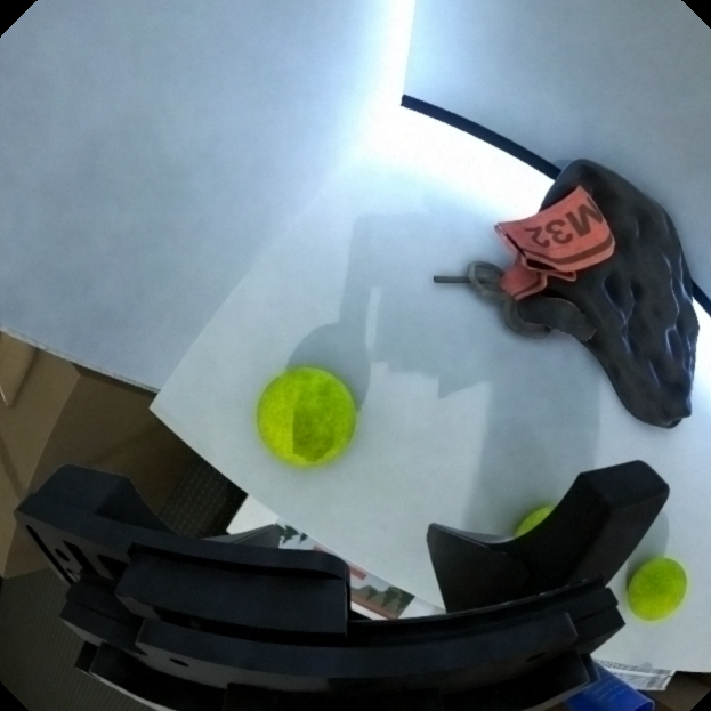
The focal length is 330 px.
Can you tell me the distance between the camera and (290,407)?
18.4cm

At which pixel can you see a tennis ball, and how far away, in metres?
(293, 427), 0.182 metres

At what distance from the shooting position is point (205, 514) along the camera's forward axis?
920 mm

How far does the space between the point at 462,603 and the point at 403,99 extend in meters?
0.426

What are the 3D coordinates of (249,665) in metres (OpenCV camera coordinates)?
(-0.010, 0.030, 0.021)

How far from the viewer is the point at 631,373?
23.8 cm

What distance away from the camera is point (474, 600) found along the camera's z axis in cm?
8.3

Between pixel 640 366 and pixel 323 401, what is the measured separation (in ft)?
0.944

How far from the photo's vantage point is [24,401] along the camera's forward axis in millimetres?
377

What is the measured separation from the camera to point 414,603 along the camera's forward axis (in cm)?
34.5

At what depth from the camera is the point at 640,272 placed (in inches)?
8.30

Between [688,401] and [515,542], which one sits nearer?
[515,542]

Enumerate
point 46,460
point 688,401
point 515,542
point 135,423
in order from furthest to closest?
point 135,423 > point 46,460 > point 688,401 > point 515,542

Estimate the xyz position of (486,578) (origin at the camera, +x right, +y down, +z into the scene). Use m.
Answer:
(0.038, 0.065, 0.077)

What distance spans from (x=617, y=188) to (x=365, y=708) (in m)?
0.335

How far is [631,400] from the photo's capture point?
24.2 centimetres

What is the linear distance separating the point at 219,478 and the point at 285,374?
929 millimetres

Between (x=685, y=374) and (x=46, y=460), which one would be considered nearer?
(x=685, y=374)
